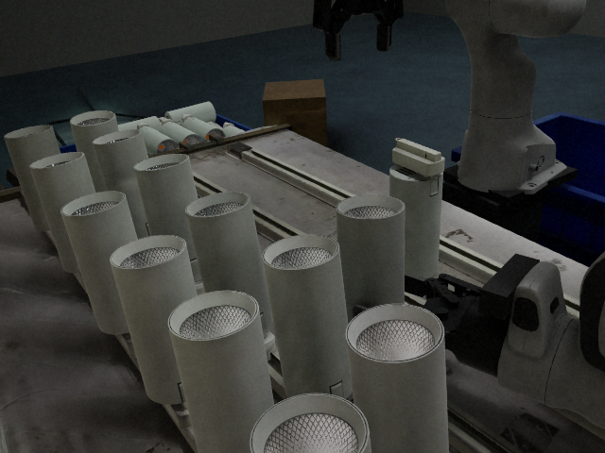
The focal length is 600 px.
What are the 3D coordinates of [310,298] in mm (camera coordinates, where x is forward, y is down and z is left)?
(556, 67, -7)

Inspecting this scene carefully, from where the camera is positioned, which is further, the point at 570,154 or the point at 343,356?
the point at 570,154

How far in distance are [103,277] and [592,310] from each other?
521 millimetres

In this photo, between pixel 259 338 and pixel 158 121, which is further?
pixel 158 121

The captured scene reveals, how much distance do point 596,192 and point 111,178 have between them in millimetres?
1254

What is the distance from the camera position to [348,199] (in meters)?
0.681

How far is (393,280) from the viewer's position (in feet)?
2.150

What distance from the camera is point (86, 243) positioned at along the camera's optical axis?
68.7 cm

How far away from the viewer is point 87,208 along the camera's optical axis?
73.3 cm

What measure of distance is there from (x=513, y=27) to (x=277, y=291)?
0.684 m

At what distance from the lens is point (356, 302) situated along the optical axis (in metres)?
0.665

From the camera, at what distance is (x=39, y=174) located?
2.685 feet

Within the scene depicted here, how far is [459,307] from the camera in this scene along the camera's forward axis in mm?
647

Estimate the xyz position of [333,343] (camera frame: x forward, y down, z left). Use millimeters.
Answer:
(583, 115, -30)

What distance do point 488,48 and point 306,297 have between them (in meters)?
0.699

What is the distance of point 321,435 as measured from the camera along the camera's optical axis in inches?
16.01

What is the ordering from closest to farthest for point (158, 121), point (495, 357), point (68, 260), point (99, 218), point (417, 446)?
point (417, 446), point (495, 357), point (99, 218), point (68, 260), point (158, 121)

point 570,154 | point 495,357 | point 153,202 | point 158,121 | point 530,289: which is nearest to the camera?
point 530,289

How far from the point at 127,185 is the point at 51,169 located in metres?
0.127

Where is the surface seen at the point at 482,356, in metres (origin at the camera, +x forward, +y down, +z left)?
(0.586, 0.128, -0.177)

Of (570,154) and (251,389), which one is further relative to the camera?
(570,154)

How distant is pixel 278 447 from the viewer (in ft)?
1.300

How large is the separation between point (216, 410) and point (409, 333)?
0.171 meters
